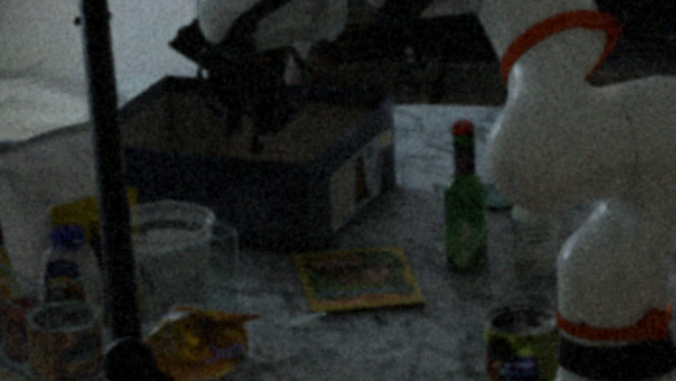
Q: Compute the norm of the vector from the clear storage container at pixel column 39, row 343 to the green sauce bottle at pixel column 458, row 244. Use feet.
A: ~1.8 feet
Q: I'd like the distance from the camera to the orange snack bag at pixel column 211, row 337. Use feet.
A: ~13.1 feet
Q: I need to know which of pixel column 532, row 176 and the hedgehog book at pixel column 381, row 291 is farther from the camera.
A: the hedgehog book at pixel column 381, row 291
Q: Which one is farther, camera-wise: pixel column 597, row 101 or the green sauce bottle at pixel column 458, row 244?
A: the green sauce bottle at pixel column 458, row 244
